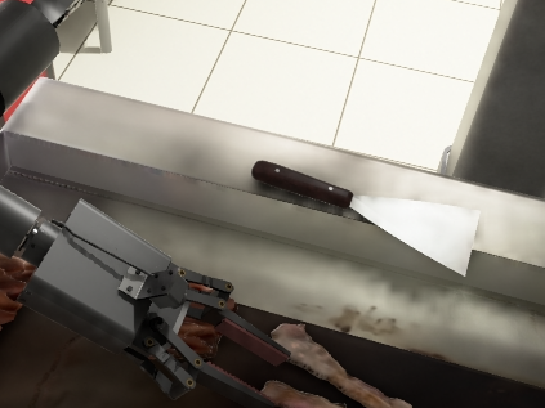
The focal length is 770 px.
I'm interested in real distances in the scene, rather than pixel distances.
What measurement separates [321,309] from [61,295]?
28.6cm

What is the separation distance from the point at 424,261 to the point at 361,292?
0.074 m

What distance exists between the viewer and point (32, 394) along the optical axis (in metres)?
0.678

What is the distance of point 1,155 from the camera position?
0.840m

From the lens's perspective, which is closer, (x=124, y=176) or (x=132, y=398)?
(x=132, y=398)

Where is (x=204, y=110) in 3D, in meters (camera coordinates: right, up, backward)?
(-0.215, 0.292, -2.407)

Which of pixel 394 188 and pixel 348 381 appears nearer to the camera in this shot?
pixel 348 381

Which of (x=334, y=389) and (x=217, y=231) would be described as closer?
(x=334, y=389)

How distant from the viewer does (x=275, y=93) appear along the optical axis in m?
2.484

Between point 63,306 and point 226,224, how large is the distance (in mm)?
279

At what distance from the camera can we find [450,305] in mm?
789

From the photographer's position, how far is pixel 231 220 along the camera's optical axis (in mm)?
836

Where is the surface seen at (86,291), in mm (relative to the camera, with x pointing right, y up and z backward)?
(-147, -69, -598)

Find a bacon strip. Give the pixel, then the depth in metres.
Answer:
[325,363], 0.713 metres

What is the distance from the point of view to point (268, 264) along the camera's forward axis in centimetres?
80.6

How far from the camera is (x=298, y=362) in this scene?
714 millimetres

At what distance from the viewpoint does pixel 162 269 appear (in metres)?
0.646

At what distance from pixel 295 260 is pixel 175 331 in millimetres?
212
